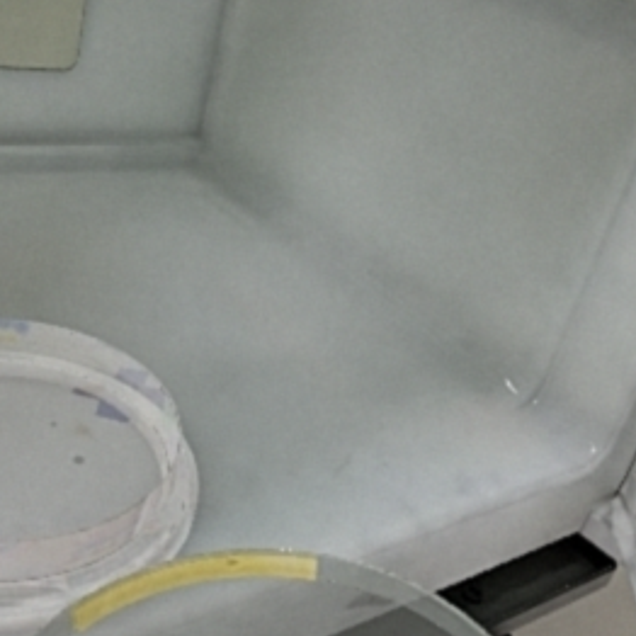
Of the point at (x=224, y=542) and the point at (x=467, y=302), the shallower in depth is the point at (x=224, y=542).
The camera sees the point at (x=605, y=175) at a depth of 11.7 inches.
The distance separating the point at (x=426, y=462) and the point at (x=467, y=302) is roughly 3.3 inches.
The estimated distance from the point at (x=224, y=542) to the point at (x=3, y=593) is 2.3 inches.
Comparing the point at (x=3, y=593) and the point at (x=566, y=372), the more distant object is the point at (x=566, y=372).
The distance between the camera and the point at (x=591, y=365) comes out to 12.4 inches.
